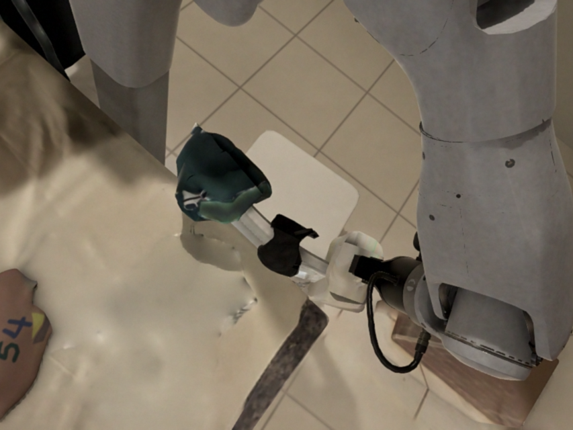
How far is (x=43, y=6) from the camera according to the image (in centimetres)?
128.5

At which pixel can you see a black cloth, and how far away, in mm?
(271, 254), 687 mm

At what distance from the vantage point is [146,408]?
0.703m

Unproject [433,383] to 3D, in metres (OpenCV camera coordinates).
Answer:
(0.547, 0.627, 1.581)

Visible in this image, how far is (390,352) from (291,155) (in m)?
0.840

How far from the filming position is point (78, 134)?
0.832 m

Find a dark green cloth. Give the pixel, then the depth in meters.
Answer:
(215, 184), 0.668 meters

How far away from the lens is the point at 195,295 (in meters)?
0.788

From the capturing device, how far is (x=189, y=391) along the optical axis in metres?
0.730

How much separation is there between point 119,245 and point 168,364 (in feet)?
0.762

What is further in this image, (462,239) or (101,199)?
(101,199)

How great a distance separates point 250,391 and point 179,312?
0.625 ft

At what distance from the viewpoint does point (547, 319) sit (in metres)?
0.314

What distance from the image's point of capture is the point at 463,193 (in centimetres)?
28.8

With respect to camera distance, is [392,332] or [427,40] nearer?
[427,40]

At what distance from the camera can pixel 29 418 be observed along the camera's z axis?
65.5 cm

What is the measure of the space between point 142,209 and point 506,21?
70.8 centimetres

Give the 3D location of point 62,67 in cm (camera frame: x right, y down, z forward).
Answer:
(-64.1, -42.1, 121.4)

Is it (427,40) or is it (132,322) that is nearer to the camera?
(427,40)
